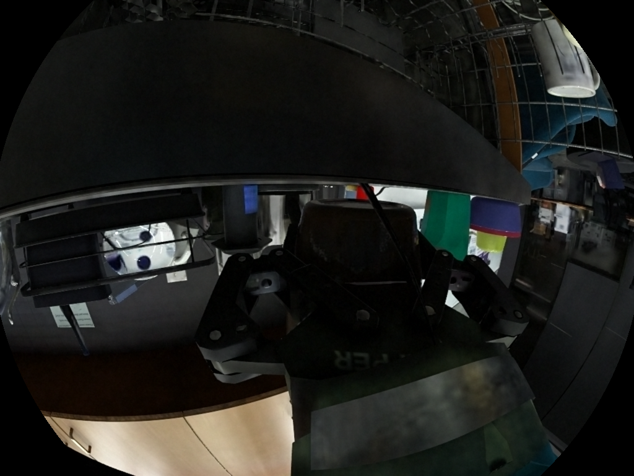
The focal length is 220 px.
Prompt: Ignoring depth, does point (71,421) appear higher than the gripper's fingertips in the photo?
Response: No.

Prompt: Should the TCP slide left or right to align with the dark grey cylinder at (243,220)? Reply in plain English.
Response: Left!

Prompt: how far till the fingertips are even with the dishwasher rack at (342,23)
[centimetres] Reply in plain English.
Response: About 6.9 cm.

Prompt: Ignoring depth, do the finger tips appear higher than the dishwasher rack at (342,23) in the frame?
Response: No.

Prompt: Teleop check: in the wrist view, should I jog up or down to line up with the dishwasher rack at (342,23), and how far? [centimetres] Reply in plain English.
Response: It's 18.6 cm up.

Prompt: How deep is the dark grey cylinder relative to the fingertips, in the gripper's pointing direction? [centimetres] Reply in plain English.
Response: That'd be 19.2 cm.

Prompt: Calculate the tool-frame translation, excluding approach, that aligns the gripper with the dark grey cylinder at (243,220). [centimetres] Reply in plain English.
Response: You'd move 15.2 cm left and 7.4 cm down.

